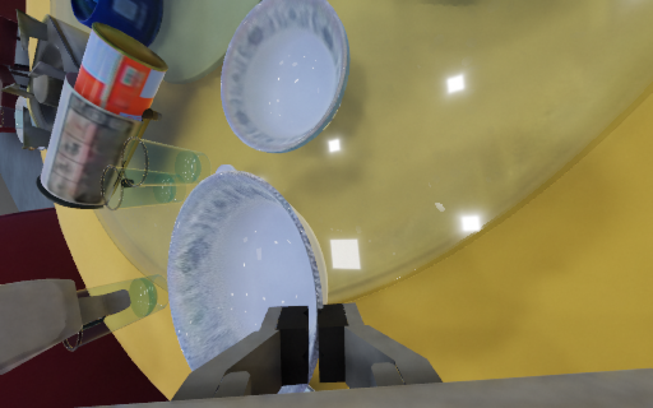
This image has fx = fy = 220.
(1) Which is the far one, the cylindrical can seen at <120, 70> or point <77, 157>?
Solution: point <77, 157>
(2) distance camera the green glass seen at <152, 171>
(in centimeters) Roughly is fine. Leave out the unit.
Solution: 22
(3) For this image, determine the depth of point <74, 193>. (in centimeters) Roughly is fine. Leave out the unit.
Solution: 31
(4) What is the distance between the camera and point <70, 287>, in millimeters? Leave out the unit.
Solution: 138
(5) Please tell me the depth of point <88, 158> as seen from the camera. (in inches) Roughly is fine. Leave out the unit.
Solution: 11
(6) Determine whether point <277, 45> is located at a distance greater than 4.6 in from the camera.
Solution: yes
